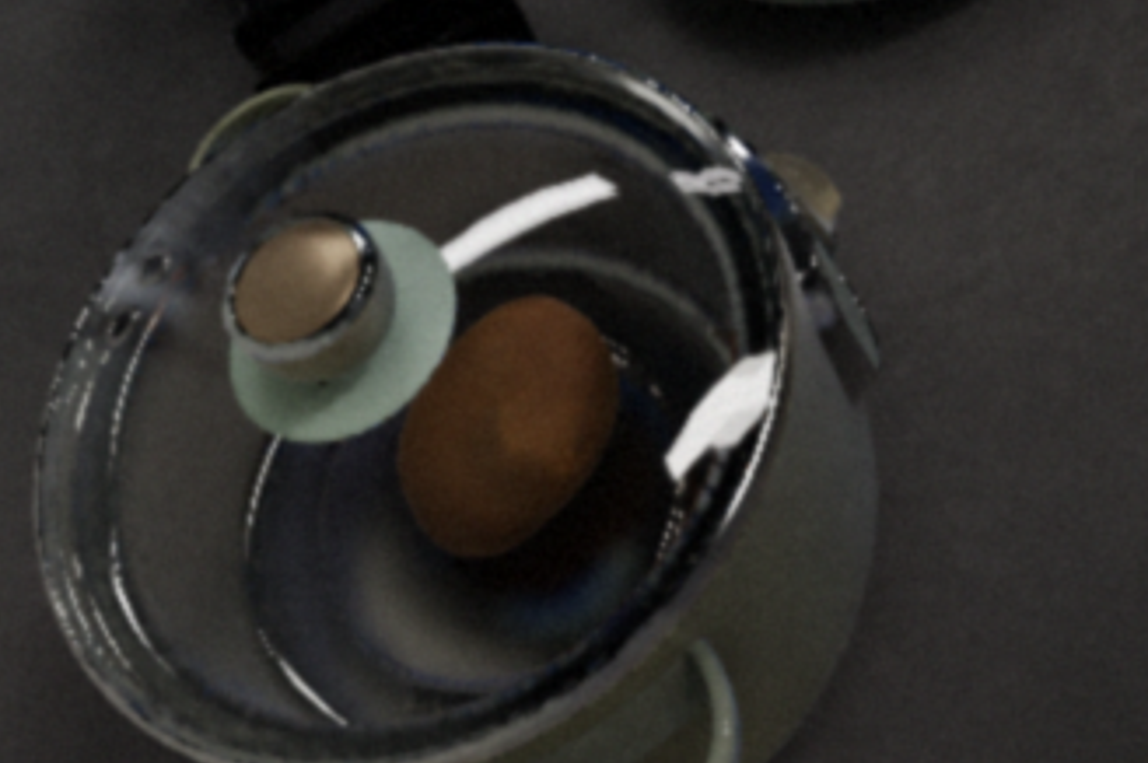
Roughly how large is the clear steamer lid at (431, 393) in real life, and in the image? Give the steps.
True size ≈ 23.2 cm
Edges: (119, 707), (706, 119)
Size in pixels = sqrt((706 - 119)^2 + (707 - 119)^2) = 831 px
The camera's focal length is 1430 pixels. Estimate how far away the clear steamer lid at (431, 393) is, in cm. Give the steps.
Depth = focal length * true size / size in pixels = 1430 * 23.2 / 831 = 39.9 cm
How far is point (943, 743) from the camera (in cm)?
43.5
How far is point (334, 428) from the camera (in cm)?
38.1
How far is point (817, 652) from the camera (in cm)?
41.0
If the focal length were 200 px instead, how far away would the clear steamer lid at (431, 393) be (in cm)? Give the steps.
Depth = focal length * true size / size in pixels = 200 * 23.2 / 831 = 5.6 cm
